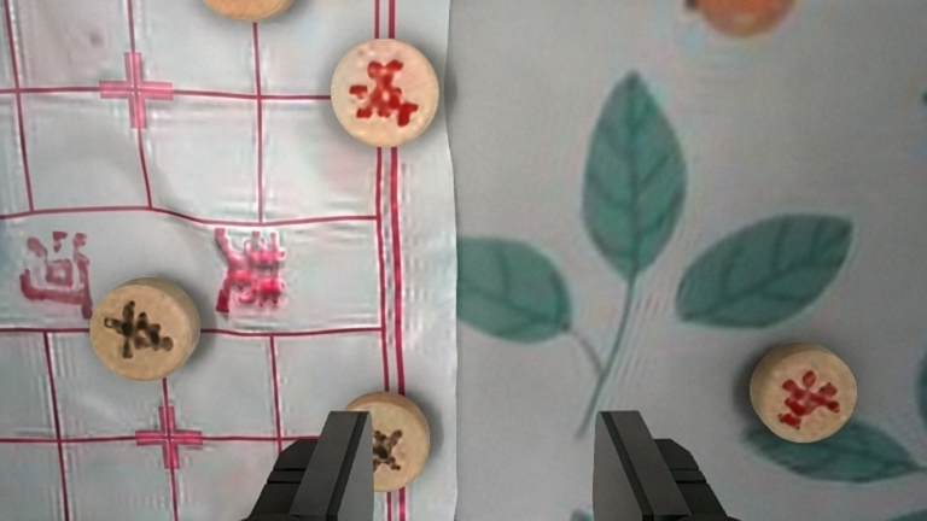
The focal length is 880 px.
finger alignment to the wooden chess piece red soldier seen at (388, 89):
Left by 0.021 m, up by 0.061 m
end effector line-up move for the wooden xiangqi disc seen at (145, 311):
Left by 0.080 m, up by 0.009 m
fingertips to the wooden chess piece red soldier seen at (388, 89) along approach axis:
0.067 m
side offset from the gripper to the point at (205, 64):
Left by 0.065 m
